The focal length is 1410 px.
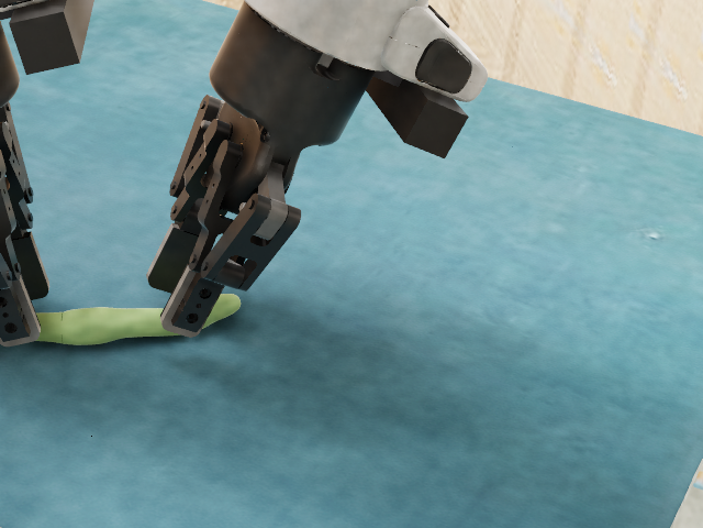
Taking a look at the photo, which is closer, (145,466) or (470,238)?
(145,466)

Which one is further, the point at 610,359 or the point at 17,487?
the point at 610,359

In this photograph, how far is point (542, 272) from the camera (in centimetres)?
88.5

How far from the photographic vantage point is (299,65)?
680 mm

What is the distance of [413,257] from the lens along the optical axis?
34.78 inches

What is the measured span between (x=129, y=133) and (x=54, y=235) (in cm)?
16.0

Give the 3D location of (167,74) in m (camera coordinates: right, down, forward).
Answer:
(-0.144, -0.148, 1.103)

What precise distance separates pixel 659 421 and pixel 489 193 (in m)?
0.269

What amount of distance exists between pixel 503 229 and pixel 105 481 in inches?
14.43

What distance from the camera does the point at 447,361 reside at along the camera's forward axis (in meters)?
0.783

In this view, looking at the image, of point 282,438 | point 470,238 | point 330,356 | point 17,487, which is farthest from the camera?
point 470,238

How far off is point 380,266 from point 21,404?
0.833 ft

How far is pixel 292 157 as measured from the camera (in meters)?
0.701

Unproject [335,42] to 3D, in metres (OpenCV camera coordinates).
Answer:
(-0.008, -0.105, 0.670)

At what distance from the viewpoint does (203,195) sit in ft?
2.491

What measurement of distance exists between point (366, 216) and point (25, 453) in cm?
32.6

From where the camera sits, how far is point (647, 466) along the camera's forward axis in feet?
2.350

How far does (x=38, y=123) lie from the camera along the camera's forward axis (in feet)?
3.276

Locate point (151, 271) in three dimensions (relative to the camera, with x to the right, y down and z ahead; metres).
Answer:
(-0.111, 0.004, 0.779)

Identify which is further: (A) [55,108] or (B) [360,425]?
(A) [55,108]

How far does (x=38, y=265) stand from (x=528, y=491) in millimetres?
287

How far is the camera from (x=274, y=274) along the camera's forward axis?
0.847 m

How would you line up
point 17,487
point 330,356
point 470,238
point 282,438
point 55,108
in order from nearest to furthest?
point 17,487 < point 282,438 < point 330,356 < point 470,238 < point 55,108
